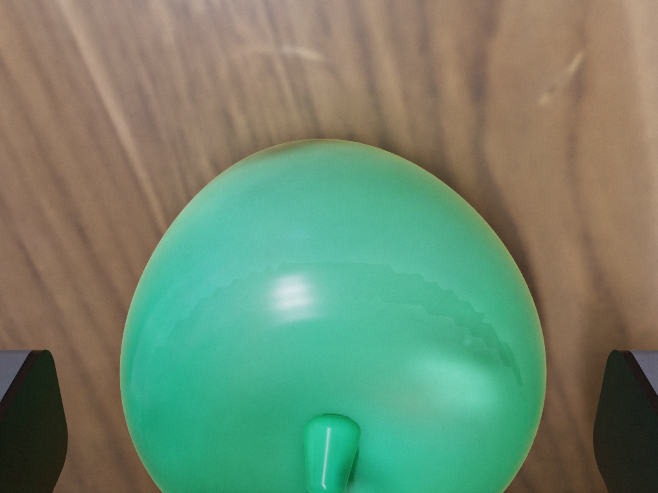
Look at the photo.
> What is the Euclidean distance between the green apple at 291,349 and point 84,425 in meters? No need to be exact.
0.12
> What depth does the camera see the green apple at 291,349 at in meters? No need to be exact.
0.10
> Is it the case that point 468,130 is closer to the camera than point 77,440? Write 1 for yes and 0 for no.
1
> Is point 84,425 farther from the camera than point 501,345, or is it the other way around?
point 84,425
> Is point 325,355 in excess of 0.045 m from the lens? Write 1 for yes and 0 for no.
1
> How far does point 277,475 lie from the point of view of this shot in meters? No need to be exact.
0.12
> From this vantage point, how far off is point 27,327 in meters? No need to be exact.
0.19
